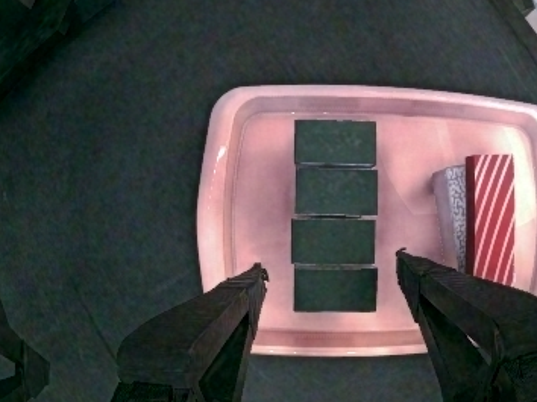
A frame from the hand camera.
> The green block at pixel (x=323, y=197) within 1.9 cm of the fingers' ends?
No
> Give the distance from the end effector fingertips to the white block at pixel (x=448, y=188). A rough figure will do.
8 cm
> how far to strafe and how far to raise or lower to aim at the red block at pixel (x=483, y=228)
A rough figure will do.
Right by 8 cm, up by 1 cm
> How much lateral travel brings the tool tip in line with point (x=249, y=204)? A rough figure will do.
Left by 4 cm
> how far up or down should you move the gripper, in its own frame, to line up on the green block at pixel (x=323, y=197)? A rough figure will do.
Up by 2 cm
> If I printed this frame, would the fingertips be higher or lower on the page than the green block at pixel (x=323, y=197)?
Lower
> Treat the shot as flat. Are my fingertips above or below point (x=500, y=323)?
Above
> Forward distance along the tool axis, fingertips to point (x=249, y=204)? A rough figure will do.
5 cm
